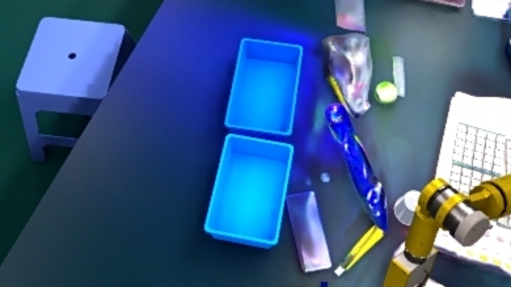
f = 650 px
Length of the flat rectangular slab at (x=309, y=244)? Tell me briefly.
Probably 0.6 feet.

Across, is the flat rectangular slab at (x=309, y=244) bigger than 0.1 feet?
Yes.

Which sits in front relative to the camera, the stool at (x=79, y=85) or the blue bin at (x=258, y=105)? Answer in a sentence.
The blue bin is in front.

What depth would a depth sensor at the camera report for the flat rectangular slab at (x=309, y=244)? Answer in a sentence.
I'd estimate 4.9 feet.

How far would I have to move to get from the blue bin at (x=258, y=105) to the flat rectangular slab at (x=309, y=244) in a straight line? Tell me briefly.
Roughly 1.3 feet in a straight line.

